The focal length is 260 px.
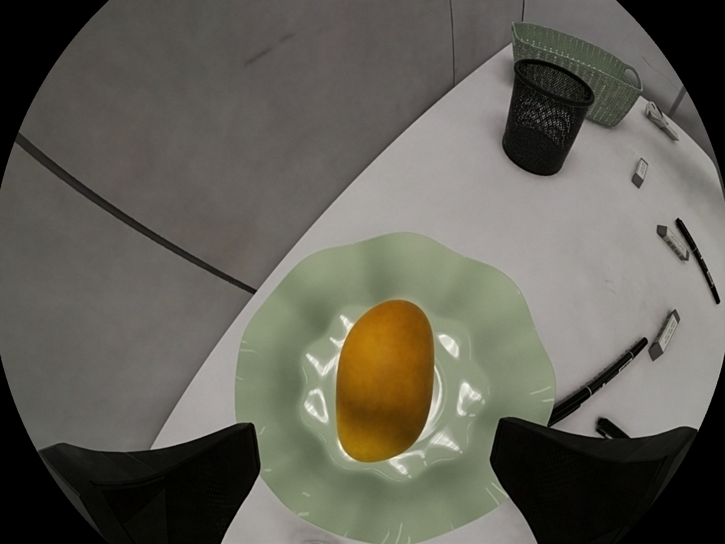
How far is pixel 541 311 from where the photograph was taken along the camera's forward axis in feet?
0.586

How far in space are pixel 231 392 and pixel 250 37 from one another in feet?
0.980

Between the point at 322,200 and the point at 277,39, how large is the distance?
0.162 m

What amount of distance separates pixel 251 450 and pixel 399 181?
25.7 cm

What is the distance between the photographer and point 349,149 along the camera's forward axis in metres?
0.237

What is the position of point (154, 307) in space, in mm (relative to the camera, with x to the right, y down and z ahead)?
(-167, 28, 157)

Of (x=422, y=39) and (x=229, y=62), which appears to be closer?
(x=229, y=62)

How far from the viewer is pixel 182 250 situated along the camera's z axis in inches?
6.21

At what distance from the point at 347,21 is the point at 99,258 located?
0.815ft

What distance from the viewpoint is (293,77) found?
144 mm

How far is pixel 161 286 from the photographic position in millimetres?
155

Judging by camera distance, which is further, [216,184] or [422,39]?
[422,39]

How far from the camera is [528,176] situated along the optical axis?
0.732 feet

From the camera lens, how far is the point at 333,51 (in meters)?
0.149

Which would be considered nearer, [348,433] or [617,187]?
[348,433]

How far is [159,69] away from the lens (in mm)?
75

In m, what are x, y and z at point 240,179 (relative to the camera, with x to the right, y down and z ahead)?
(-0.090, -0.068, 0.166)
